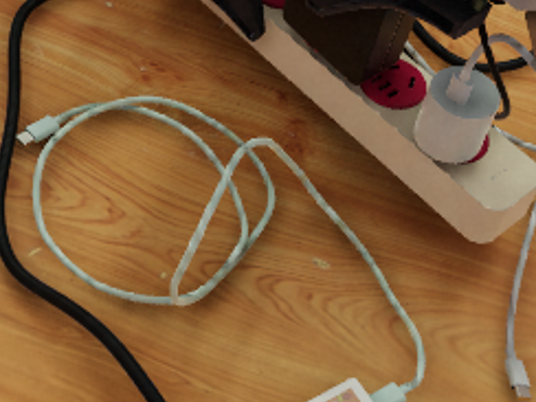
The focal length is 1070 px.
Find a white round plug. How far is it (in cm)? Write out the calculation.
Position in the image: (458, 124)
Edges: (424, 103), (489, 127)
Apparent size = √((489 - 424)² + (127 - 103)²) = 69 px
Real size ≈ 3.4 cm
Distance from the camera = focal length · real size / apparent size = 1070 · 3.4 / 69 = 52.7 cm
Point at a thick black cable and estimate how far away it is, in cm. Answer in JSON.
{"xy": [1, 229], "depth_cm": 52.1}
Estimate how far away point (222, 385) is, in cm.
50.7
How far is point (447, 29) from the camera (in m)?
0.449
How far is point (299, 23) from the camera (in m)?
0.566
